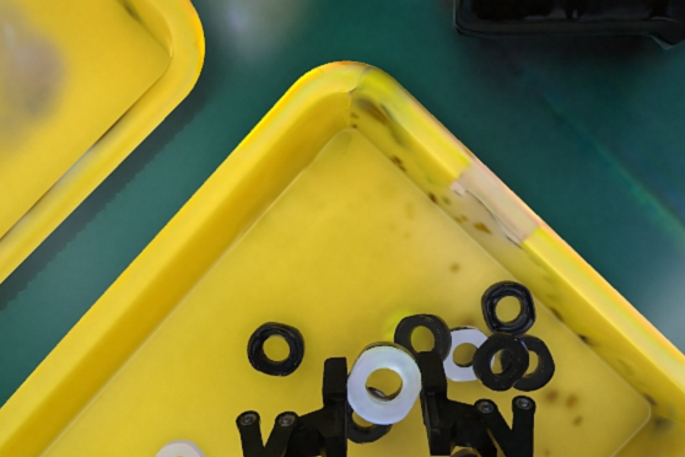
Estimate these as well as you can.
how much do we shift the wrist sideways to center the fingers on the black ring at pixel [291, 338]
(in centimetres)
left: 4.1 cm
Is the tool tip left of the white ring at pixel [465, 337]? True or false?
true
